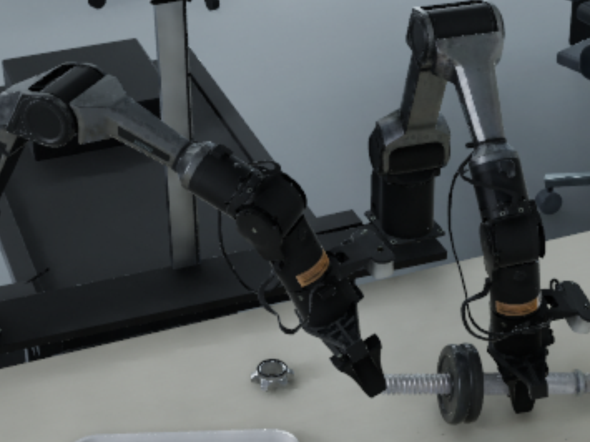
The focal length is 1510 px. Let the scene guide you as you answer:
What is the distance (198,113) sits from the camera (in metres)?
2.440

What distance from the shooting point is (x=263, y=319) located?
77.25 inches

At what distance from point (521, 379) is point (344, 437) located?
0.218 meters

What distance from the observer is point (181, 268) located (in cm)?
201.0

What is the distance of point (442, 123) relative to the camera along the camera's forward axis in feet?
6.393

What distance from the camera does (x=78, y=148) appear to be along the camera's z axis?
232.3 centimetres

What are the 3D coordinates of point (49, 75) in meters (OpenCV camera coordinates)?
(-0.272, -0.161, 1.659)

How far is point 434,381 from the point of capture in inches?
68.80

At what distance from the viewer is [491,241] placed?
164.5 centimetres

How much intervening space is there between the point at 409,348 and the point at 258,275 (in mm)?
230

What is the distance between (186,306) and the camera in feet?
6.343

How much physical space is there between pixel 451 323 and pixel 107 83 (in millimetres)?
590

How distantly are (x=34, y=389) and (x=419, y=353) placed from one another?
0.478m

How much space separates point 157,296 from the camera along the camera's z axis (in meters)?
1.954

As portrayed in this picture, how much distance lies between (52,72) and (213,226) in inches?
21.48

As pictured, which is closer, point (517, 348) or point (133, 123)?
point (133, 123)

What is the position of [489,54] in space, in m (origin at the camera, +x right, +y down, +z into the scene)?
(0.219, -0.188, 1.692)

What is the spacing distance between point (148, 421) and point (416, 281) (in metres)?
0.442

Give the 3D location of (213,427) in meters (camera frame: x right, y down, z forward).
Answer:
(-0.095, 0.242, 1.777)
